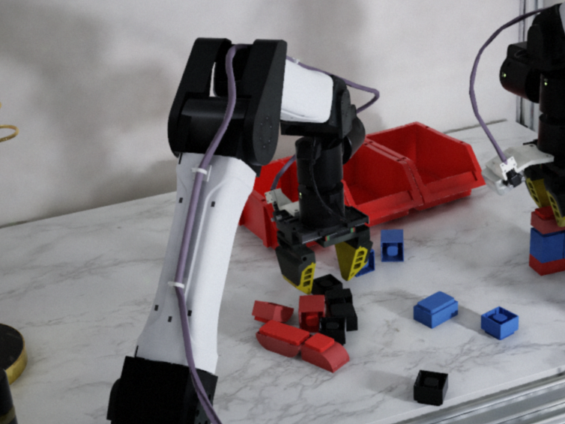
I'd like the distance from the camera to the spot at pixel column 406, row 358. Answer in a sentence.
The spot at pixel column 406, row 358 has a depth from the camera of 1.12 m.
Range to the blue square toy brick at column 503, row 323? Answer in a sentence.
Along the camera's viewing axis, the blue square toy brick at column 503, row 323 is 1.13 m out.
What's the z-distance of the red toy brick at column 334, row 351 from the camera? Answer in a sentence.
The red toy brick at column 334, row 351 has a depth from the camera of 1.12 m.
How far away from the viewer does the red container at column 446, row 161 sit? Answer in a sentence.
The red container at column 446, row 161 is at a depth of 1.55 m.
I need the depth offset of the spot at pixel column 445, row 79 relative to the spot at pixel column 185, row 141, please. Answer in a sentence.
Along the optical axis, the spot at pixel column 445, row 79 is offset behind the spot at pixel column 185, row 141 by 0.86 m.
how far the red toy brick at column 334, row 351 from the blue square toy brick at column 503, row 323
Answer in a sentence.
As the crow flies, the red toy brick at column 334, row 351 to the blue square toy brick at column 503, row 323 is 0.20 m.
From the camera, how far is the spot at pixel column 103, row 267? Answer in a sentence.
Along the camera's viewing axis, the spot at pixel column 103, row 267 is 1.38 m out.
